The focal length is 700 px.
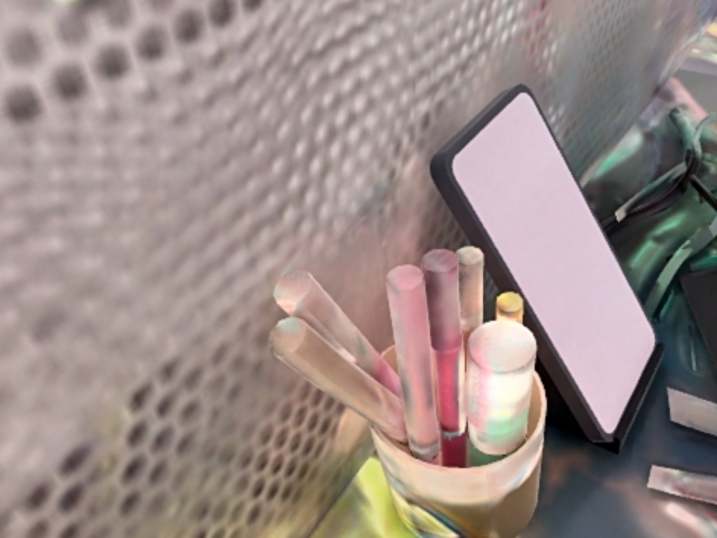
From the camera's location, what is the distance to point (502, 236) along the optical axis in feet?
0.970

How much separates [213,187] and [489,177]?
0.450 feet

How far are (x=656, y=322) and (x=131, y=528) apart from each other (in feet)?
0.987

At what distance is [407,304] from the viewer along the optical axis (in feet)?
0.737

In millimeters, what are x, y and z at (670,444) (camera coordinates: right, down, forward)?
(154, 87, 330)

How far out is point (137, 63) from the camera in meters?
0.166

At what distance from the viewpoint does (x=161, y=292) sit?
0.197 metres

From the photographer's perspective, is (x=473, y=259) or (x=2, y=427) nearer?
(x=2, y=427)

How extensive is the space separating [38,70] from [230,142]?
58 mm

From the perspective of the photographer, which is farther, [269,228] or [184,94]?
[269,228]

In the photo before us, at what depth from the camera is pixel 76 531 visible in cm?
19.6

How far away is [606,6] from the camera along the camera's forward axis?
42.1 centimetres

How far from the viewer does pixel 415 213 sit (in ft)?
1.004

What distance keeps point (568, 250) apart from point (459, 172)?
0.255 ft

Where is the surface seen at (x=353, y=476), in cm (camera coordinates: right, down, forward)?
(-0.2, 10.0, 34.1)

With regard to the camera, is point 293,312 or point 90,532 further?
point 293,312

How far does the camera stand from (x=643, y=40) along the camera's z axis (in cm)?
50.3
